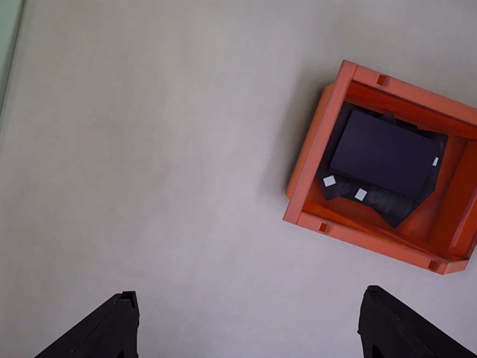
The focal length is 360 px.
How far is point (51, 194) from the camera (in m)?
0.346
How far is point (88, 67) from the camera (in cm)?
32.9
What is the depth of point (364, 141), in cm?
32.1
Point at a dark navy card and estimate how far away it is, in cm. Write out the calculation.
Position in the image: (359, 147)
Endpoints: (341, 137), (428, 172)
Size in the image = √((428 - 341)² + (172 - 137)²) = 94 px
Actual size ≈ 8.6 cm
Distance = focal length · actual size / size in the image = 360 · 8.6 / 94 = 32.9 cm
